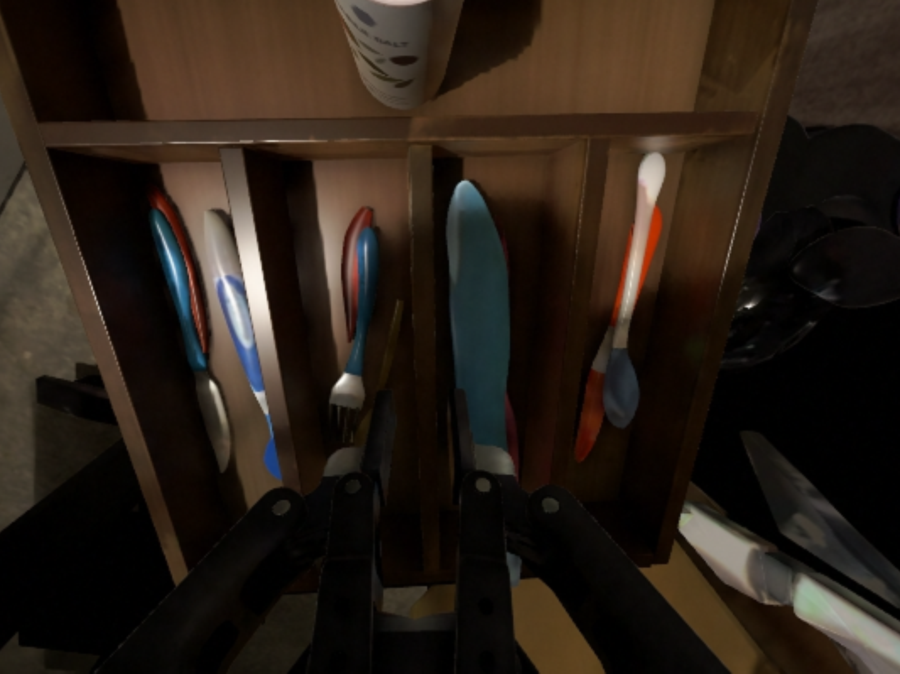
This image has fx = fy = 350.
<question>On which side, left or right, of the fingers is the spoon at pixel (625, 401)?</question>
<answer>right</answer>
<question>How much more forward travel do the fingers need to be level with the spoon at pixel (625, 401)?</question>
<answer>3.9 cm</answer>
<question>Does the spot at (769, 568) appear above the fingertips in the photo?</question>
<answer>no</answer>
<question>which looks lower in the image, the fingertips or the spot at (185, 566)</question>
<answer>the spot at (185, 566)</answer>
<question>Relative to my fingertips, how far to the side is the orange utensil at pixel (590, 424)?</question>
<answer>9.7 cm to the right</answer>
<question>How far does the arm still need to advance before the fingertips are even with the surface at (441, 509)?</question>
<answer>2.7 cm</answer>
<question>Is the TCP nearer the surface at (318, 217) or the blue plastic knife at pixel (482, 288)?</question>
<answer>the blue plastic knife at pixel (482, 288)</answer>
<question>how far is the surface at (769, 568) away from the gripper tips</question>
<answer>37.6 cm</answer>
